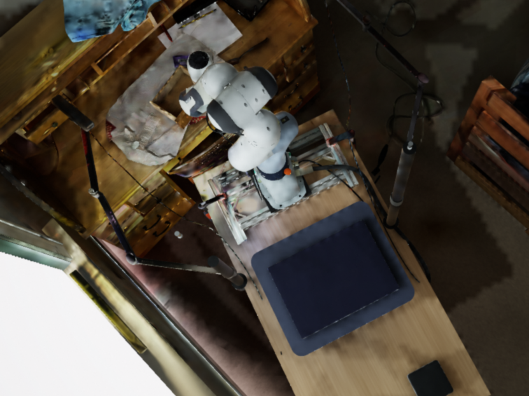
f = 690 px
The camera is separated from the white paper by 2.78 m.
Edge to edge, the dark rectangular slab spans 0.36 m.
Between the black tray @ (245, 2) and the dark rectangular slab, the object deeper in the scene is the black tray.
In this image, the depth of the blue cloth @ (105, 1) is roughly 2.29 m.
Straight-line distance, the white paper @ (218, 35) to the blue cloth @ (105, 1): 0.58 m.
